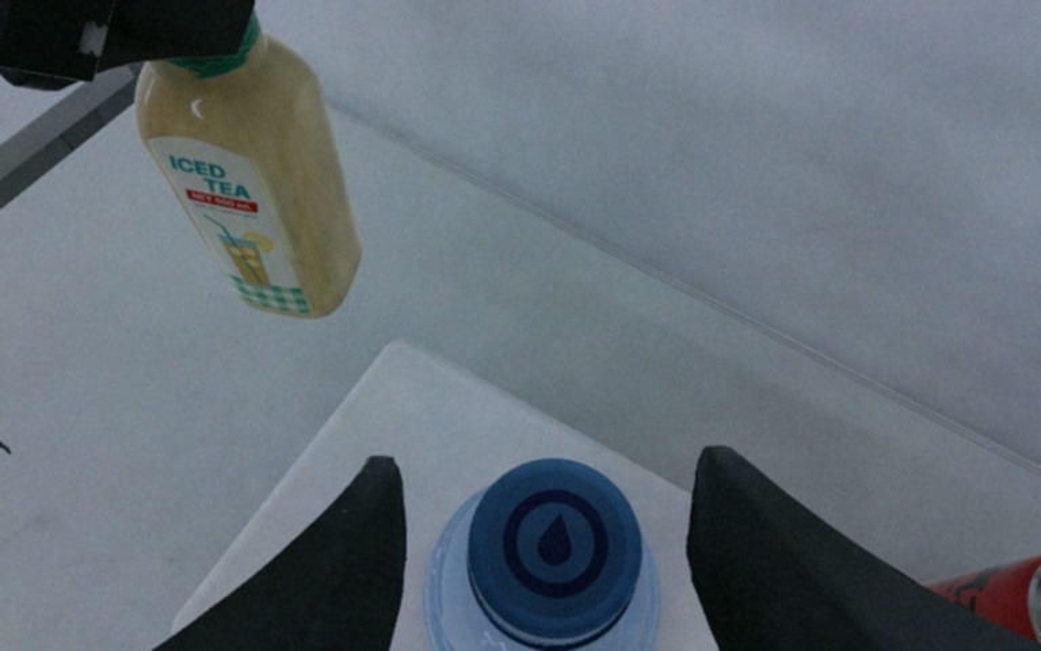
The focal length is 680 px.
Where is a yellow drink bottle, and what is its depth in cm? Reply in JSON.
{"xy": [260, 137], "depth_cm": 25.1}
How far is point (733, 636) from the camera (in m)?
0.10
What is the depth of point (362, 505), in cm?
9.4
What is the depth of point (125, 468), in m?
0.43
